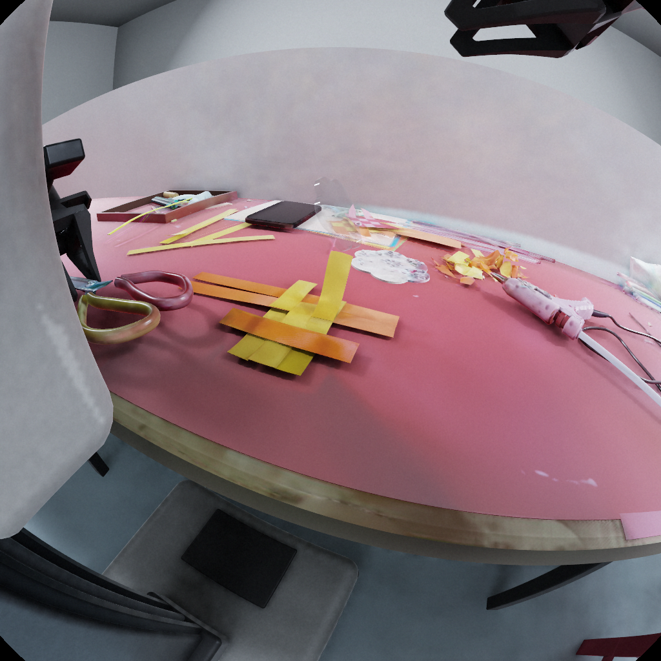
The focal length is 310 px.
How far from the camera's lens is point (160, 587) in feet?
1.30

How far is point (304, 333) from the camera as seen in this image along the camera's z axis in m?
0.23

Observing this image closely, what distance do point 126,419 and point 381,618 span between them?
2.607 feet

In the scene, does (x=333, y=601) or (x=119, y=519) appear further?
(x=119, y=519)

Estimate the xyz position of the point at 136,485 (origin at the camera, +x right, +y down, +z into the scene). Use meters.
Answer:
(-0.602, 0.482, 0.748)

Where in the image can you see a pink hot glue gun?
(529,295)

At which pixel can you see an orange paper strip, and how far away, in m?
[330, 343], 0.219 m

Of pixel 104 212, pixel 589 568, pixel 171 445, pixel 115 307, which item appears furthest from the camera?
pixel 104 212

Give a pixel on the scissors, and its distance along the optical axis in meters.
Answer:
(146, 325), 0.184 meters

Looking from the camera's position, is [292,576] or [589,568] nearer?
[589,568]

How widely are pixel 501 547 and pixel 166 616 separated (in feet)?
1.53

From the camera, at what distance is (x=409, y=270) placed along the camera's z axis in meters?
0.36

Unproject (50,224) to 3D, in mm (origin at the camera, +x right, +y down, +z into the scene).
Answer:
(-83, -32, 62)

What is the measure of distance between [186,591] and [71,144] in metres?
0.71

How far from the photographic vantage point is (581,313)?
0.28 m

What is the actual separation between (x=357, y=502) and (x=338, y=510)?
0.01m

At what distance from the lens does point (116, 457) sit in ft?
2.66

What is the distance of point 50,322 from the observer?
0.07m

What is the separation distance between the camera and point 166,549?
47.2 centimetres

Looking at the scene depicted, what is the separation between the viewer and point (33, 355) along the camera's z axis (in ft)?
0.20
